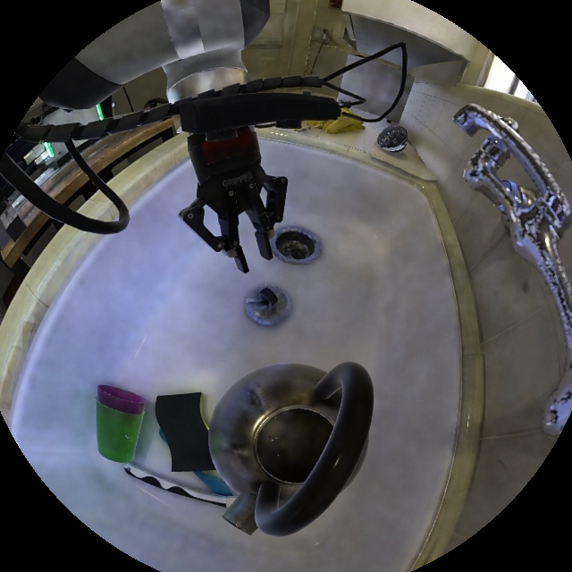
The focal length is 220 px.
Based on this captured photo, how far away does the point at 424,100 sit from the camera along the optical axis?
437 mm

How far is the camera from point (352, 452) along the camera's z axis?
2.71 inches

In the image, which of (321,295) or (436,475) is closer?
(436,475)

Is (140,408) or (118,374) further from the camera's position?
(118,374)

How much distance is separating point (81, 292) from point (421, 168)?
2.268 ft

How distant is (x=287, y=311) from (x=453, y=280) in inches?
10.38

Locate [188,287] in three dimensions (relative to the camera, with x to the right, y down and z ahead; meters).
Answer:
(-0.179, 0.002, 0.366)

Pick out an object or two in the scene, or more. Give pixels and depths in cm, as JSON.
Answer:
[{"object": "faucet", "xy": [475, 172], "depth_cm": 12.1}, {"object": "blue utensil", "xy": [207, 481], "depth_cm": 19.5}, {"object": "steel kettle", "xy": [288, 420], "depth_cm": 26.2}]

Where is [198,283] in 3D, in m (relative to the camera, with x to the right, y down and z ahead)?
(-0.160, -0.004, 0.373)

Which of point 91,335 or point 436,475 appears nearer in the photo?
point 436,475

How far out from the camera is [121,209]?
3.62 inches

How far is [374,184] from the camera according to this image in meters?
0.406

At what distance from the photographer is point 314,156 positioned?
402 millimetres

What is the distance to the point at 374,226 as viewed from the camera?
48.2 cm

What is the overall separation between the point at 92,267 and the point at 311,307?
0.349 metres

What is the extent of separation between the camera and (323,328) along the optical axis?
1.156 feet

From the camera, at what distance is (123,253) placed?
0.814ft

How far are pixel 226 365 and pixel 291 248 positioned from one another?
30.8cm
